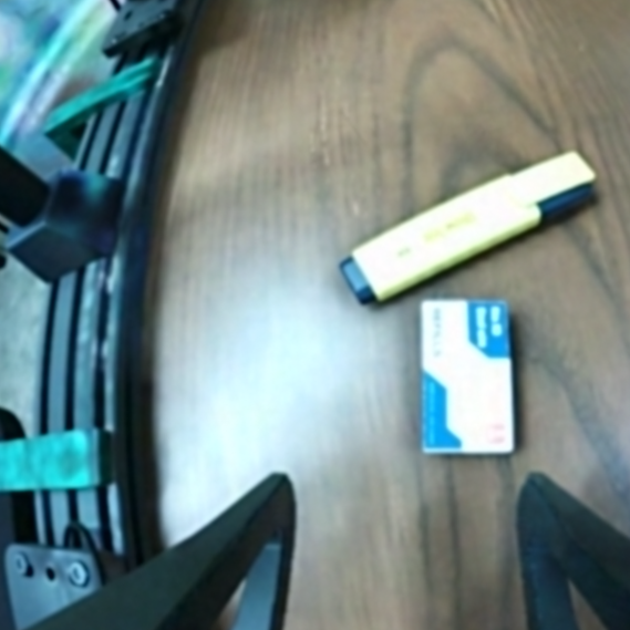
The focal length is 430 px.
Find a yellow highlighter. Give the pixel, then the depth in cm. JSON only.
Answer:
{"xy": [411, 250], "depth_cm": 16.2}

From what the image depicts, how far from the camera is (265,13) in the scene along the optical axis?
0.28 meters

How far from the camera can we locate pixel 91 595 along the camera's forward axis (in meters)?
0.04

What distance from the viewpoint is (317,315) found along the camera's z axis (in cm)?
17.8

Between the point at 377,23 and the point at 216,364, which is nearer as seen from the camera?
the point at 216,364

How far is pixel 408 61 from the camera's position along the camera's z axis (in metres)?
0.22

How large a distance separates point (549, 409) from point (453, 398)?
0.04 metres

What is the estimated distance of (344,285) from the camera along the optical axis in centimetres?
18.0

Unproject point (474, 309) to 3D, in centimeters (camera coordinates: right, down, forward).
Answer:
(5.6, -0.3, 14.7)

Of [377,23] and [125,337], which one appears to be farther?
[377,23]

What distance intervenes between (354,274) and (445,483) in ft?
0.28

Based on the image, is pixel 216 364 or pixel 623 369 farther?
pixel 216 364

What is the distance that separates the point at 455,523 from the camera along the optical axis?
0.446 feet

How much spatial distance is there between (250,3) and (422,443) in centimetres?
35.2

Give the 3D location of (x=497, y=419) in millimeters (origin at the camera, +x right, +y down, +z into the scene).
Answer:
(61, 34, 132)

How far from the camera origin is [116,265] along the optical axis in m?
0.19

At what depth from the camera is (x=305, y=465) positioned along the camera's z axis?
158 millimetres

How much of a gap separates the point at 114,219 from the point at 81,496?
130mm
